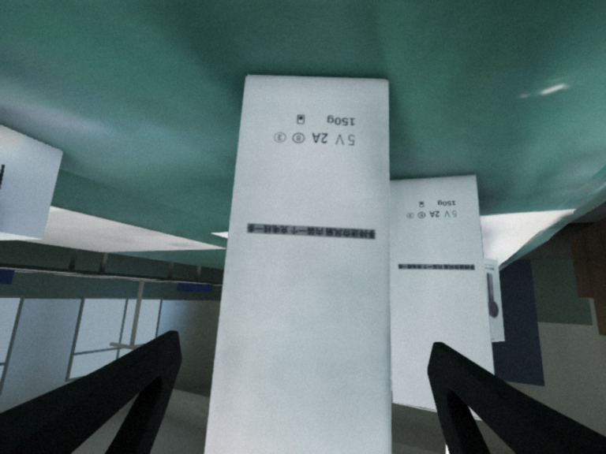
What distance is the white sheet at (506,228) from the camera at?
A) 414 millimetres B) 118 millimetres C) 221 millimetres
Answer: A
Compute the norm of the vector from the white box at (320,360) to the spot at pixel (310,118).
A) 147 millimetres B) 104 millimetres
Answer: B
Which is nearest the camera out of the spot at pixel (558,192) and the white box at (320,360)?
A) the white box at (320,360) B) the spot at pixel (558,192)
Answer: A
